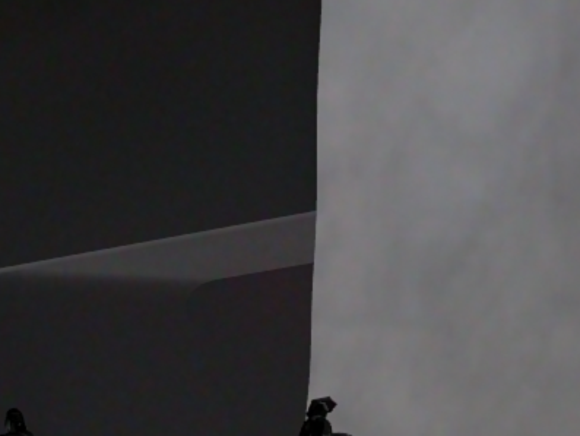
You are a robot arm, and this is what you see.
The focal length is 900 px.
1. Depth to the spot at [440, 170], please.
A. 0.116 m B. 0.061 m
A. 0.116 m
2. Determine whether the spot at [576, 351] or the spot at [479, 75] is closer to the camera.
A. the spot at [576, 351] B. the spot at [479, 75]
B. the spot at [479, 75]
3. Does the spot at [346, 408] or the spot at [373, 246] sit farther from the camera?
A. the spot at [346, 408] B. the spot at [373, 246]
A. the spot at [346, 408]
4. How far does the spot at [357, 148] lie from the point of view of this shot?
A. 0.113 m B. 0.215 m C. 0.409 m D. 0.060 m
A. 0.113 m
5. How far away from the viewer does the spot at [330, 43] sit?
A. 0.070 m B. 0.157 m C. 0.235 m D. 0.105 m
D. 0.105 m
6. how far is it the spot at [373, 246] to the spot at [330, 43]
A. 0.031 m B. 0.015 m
A. 0.031 m
